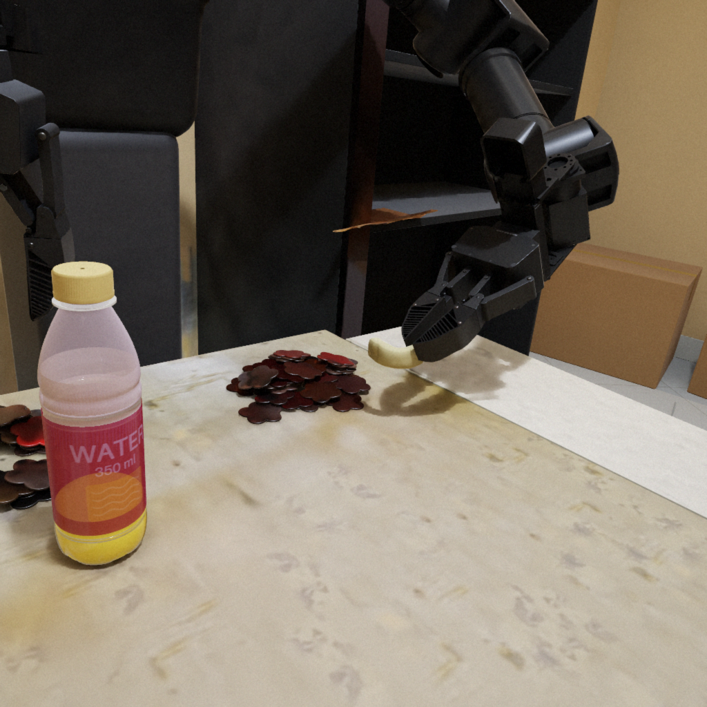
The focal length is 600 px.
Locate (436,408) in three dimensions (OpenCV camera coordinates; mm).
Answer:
(85, 56, 614)

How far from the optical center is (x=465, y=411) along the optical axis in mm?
614

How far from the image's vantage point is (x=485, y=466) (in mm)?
521

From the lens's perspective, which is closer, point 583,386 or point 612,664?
point 612,664

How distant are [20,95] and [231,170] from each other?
33.56 inches

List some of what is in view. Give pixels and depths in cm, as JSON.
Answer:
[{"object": "flower-shaped disc", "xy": [260, 376], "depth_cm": 59.9}, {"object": "curved yellow block", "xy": [407, 358], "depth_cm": 55.2}, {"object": "plastic bottle", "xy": [108, 365], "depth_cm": 32.5}]

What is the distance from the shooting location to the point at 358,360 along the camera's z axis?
0.709 metres

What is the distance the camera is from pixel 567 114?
1.548 m

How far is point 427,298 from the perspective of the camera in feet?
1.911

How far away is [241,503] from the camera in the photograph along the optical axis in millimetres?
442

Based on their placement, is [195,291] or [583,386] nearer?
[583,386]

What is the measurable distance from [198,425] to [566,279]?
203.7 centimetres

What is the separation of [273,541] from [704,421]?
80.01 inches

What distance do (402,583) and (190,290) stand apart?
1058 mm

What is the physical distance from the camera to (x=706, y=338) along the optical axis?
2151 millimetres

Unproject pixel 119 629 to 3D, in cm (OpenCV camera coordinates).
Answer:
(-12.9, 15.2, 33.2)

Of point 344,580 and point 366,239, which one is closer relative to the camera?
point 344,580

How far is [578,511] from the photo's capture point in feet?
1.553
